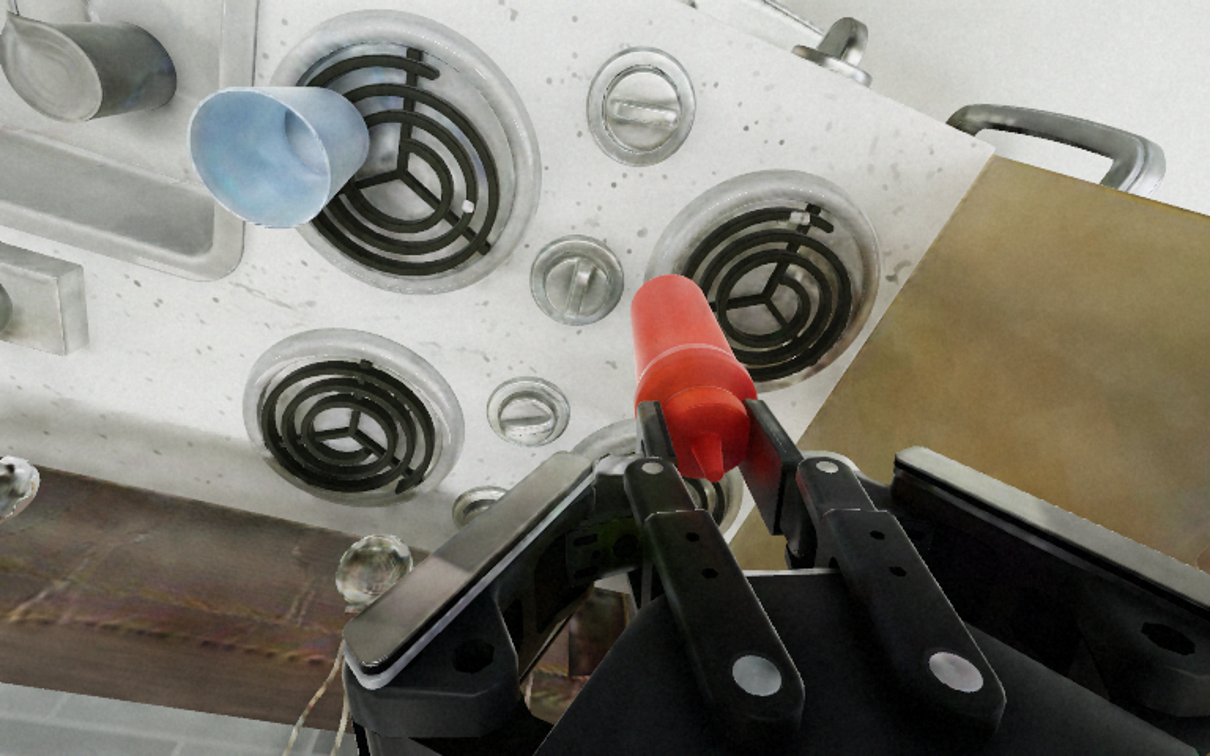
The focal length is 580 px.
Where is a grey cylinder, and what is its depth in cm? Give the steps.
Position in the image: (100, 76)
Edge pixels: (82, 122), (92, 22)
Span in the image = sqrt((92 - 82)^2 + (122 - 22)^2) = 100 px
Physical span ≈ 5.2 cm
Depth = focal length * physical span / span in the image = 580 * 5.2 / 100 = 30.2 cm
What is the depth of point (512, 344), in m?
0.35
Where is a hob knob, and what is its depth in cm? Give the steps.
Position in the image: (646, 112)
Edge pixels: (603, 109), (680, 109)
Span in the image = 680 - 603 = 77 px
Physical span ≈ 3.6 cm
Depth = focal length * physical span / span in the image = 580 * 3.6 / 77 = 27.1 cm
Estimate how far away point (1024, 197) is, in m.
0.28
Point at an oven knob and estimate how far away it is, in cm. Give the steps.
Position in the image: (838, 44)
Edge pixels: (830, 69), (852, 17)
Span in the image = sqrt((852 - 830)^2 + (69 - 17)^2) = 56 px
Physical span ≈ 3.1 cm
Depth = focal length * physical span / span in the image = 580 * 3.1 / 56 = 32.1 cm
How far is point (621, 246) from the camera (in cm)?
32.0
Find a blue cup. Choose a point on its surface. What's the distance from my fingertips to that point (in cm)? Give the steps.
Where the fingertips would meet: pixel (699, 429), depth ≈ 17.2 cm
Blue cup: pixel (235, 133), depth ≈ 23.1 cm
Ahead = object depth - fingertip depth = 23.1 - 17.2 = 5.9 cm
Right of the fingertips ≈ -17.5 cm
Down from the fingertips ≈ -11.3 cm
Straight-line distance = sqrt(ahead^2 + right^2 + down^2) = sqrt(5.9^2 + (-17.5)^2 + (-11.3)^2) = 21.7 cm
